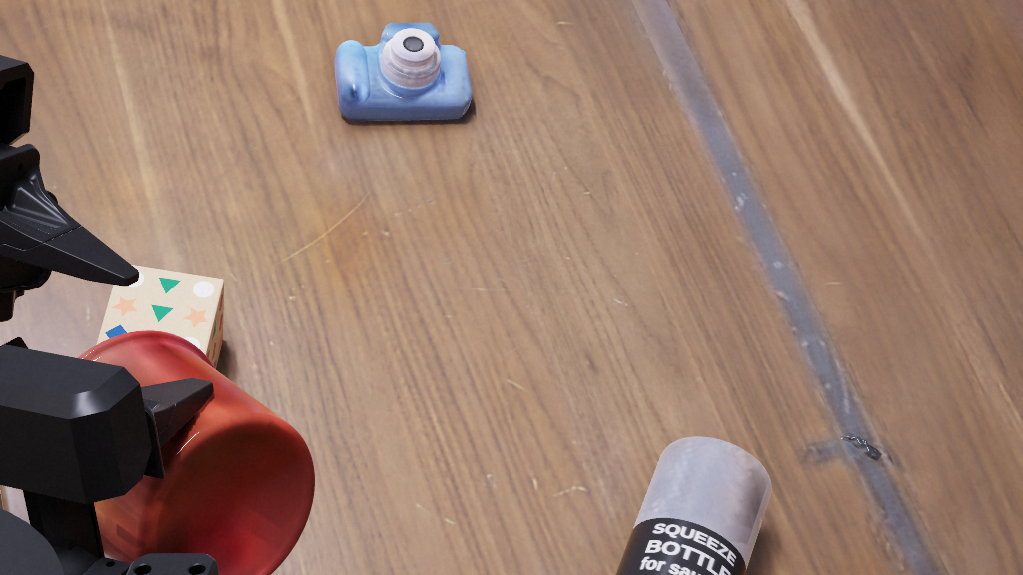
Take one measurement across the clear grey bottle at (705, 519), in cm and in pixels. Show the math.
Actual size: about 6.1 cm
Endpoints: (644, 499), (757, 536)
Size in pixels = sqrt((757 - 644)^2 + (536 - 499)^2) = 119 px
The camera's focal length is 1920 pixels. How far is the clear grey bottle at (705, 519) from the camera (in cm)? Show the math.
Depth = focal length * actual size / size in pixels = 1920 * 6.1 / 119 = 98.4 cm
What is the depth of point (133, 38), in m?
1.204
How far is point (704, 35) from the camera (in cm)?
127.0
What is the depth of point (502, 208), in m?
1.161
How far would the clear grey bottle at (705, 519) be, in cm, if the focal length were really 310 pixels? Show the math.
Depth = focal length * actual size / size in pixels = 310 * 6.1 / 119 = 15.9 cm
